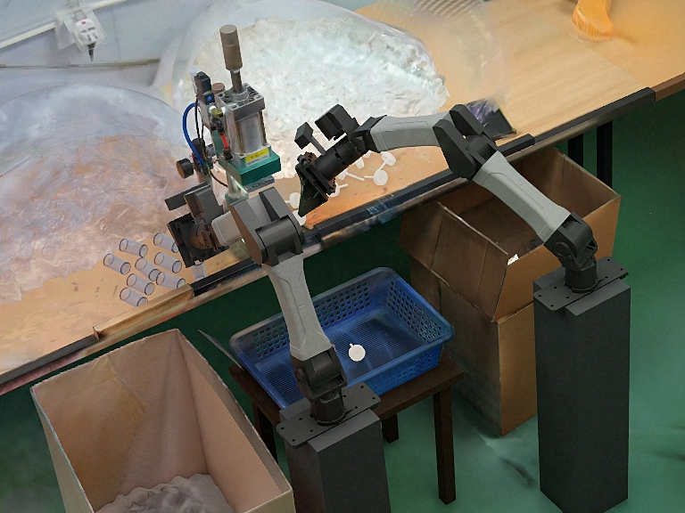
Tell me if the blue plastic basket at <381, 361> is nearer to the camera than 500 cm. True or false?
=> True.
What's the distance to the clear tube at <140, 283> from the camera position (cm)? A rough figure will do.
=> That's 343 cm.
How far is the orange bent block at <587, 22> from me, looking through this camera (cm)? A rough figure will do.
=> 402 cm from the camera.
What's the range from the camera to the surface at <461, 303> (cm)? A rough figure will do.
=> It's about 376 cm away.
